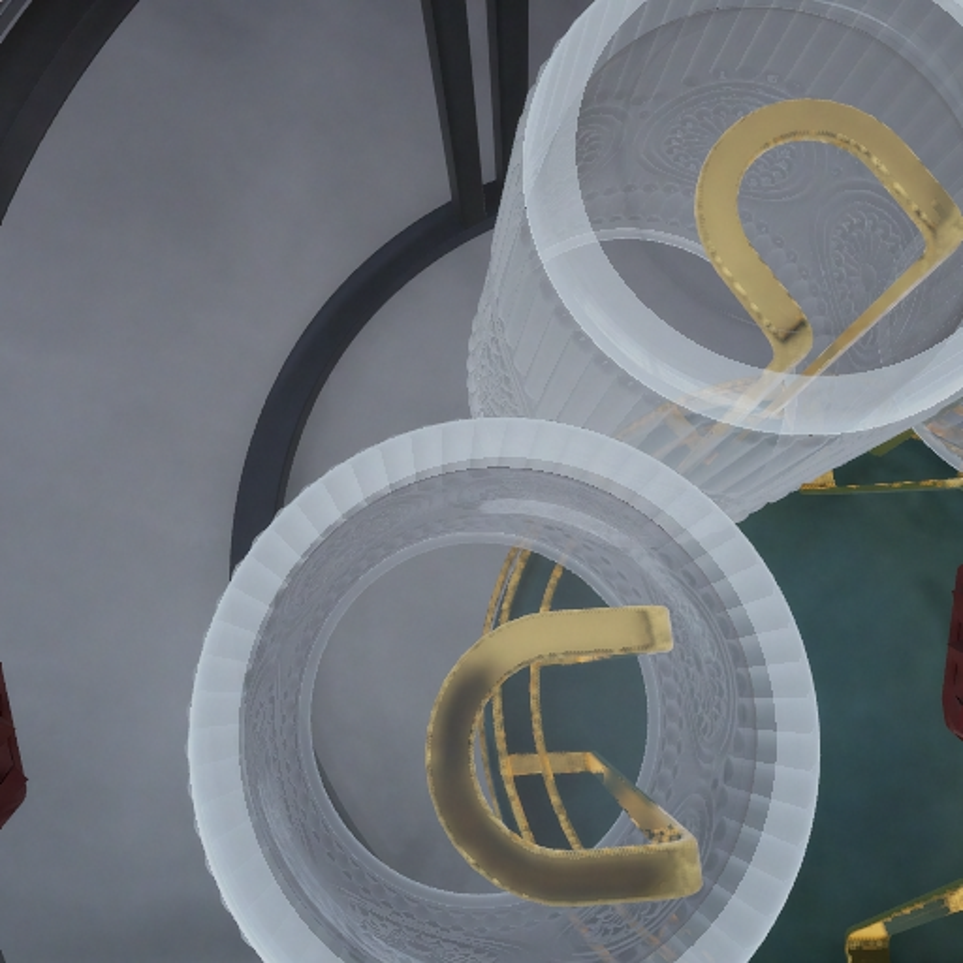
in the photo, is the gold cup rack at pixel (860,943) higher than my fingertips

No.

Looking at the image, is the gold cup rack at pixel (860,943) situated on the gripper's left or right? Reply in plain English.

For the gold cup rack at pixel (860,943), it's right.

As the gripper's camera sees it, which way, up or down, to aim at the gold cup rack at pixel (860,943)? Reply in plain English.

Go down to aim at the gold cup rack at pixel (860,943).

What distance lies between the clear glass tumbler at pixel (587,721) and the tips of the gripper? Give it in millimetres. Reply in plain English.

The fingertips are 15 mm from the clear glass tumbler at pixel (587,721).

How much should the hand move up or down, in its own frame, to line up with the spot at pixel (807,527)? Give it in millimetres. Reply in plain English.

The TCP, moving up or down in the gripper's own frame to center on the spot at pixel (807,527), needs to go 41 mm down.

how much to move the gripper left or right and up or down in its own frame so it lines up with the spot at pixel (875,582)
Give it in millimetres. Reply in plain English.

Aligning the claw with the spot at pixel (875,582) in gripper coordinates takes 128 mm right and 55 mm down.

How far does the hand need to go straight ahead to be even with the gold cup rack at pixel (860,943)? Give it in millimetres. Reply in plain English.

The gold cup rack at pixel (860,943) is 88 mm ahead.

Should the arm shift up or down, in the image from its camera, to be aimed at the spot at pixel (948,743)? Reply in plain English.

Should be down.

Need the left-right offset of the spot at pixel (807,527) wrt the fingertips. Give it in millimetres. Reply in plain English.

110 mm right, more or less.

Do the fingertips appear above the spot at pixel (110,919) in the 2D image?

Yes.

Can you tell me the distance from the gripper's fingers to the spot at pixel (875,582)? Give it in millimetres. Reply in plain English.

That's about 213 mm.

